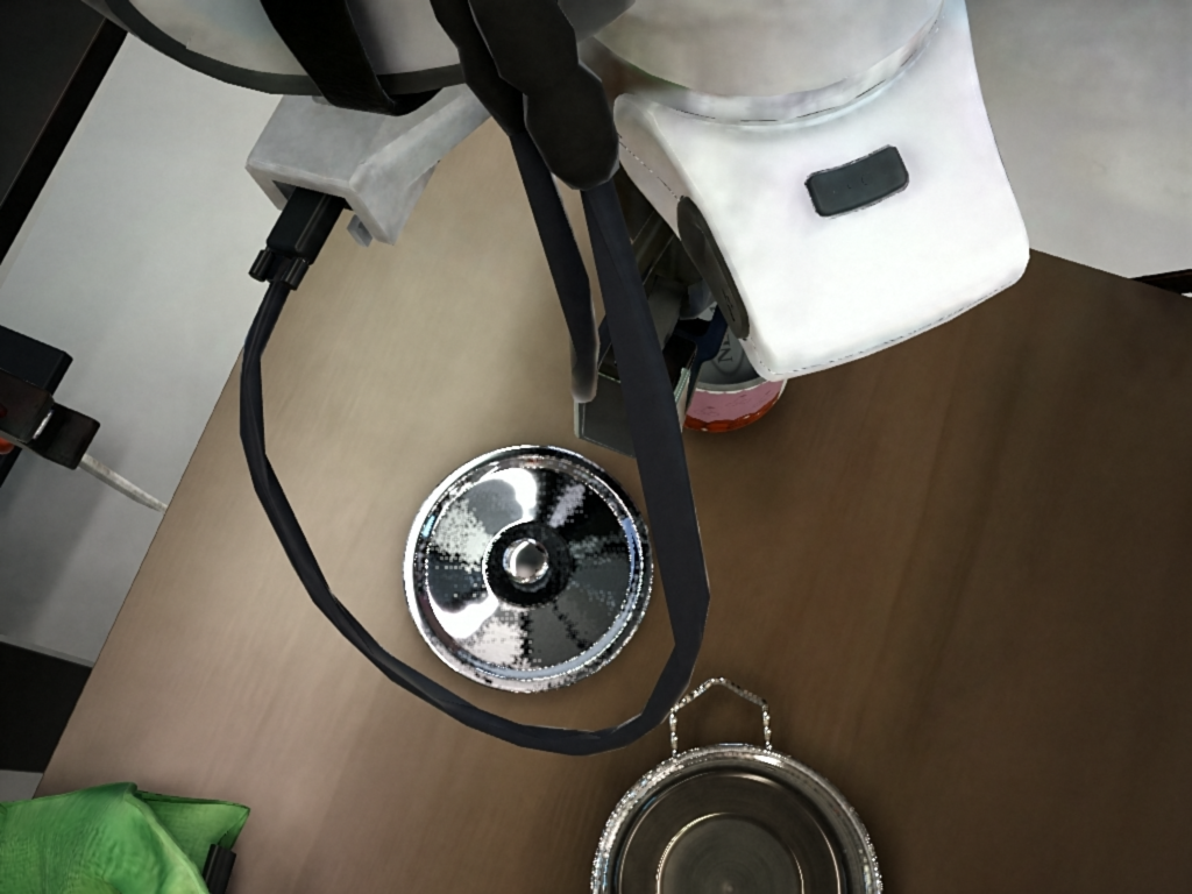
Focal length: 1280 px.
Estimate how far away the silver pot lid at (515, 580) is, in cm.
49.8
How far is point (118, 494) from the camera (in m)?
1.26
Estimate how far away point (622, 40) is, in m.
0.26
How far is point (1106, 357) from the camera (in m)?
0.52
